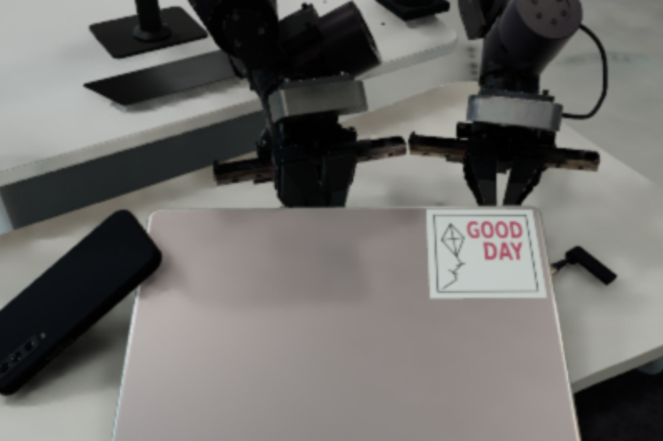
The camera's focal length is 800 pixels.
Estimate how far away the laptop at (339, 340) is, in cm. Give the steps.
Real size ~ 32.4 cm
Edges: (126, 347), (562, 334)
Apparent size = sqrt((562 - 126)**2 + (347 - 334)**2) = 436 px
Distance from the camera = focal length * real size / apparent size = 800 * 32.4 / 436 = 59.4 cm
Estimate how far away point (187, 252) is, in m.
0.633
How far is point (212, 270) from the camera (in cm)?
62.4
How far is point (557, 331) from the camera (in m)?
0.606
